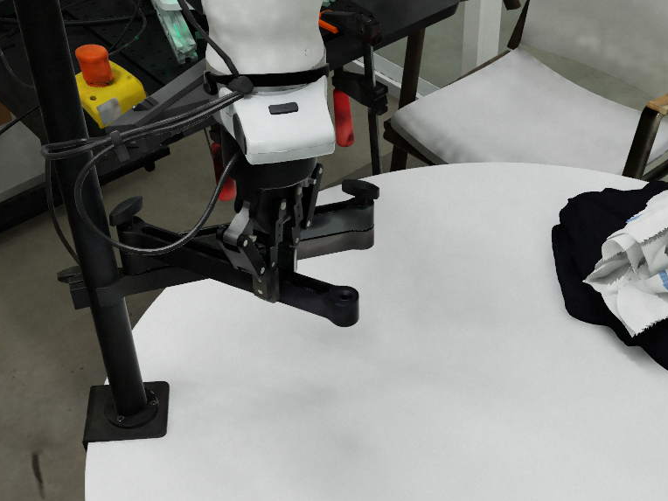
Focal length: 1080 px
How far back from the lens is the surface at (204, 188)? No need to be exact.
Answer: It's 263 cm away.
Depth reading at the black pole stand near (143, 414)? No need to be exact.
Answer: Approximately 112 cm.
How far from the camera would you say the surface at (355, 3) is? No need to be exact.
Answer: It's 148 cm away.
